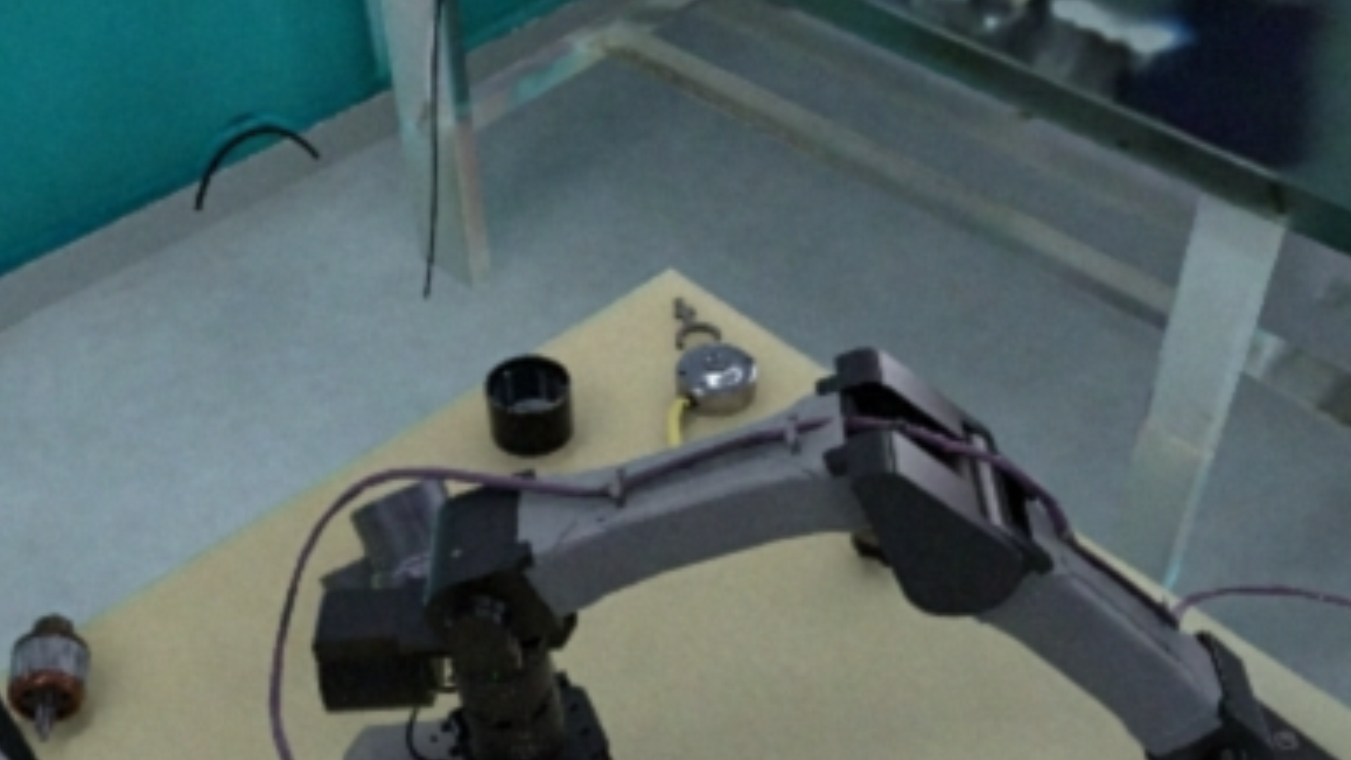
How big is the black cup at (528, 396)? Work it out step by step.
Physical span ≈ 9.0 cm
Endpoints: (528, 354), (528, 458)
Span in the image = 458 - 354 = 104 px
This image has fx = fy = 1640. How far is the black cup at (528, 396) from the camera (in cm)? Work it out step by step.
Depth = focal length * physical span / span in the image = 1640 * 9.0 / 104 = 141.9 cm
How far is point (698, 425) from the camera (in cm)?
137.7
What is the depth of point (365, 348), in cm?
259.4
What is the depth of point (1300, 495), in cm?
238.8
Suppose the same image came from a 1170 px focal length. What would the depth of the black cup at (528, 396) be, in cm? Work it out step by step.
Depth = focal length * physical span / span in the image = 1170 * 9.0 / 104 = 101.2 cm
